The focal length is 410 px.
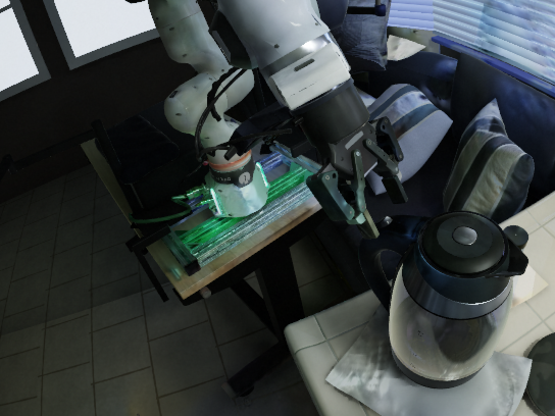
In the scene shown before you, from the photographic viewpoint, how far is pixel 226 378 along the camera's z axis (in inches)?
61.04

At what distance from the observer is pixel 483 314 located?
0.386 metres

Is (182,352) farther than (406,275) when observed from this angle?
Yes

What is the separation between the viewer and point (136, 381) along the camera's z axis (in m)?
1.586

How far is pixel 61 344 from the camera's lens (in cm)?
178.7

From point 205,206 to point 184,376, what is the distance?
81.7 cm

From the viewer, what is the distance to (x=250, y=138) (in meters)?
0.436

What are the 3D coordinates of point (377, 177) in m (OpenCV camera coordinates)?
(0.388, -0.114, 1.537)

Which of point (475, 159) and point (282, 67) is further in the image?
point (475, 159)

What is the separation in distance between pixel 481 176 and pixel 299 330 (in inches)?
31.59

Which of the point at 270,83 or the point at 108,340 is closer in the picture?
the point at 270,83

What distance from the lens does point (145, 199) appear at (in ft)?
3.867

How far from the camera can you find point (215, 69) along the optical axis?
885 millimetres

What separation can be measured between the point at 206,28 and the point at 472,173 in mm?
869

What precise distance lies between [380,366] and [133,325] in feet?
5.173

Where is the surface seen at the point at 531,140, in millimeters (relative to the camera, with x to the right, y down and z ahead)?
(883, -222, 1213)

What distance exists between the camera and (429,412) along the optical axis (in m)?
0.472
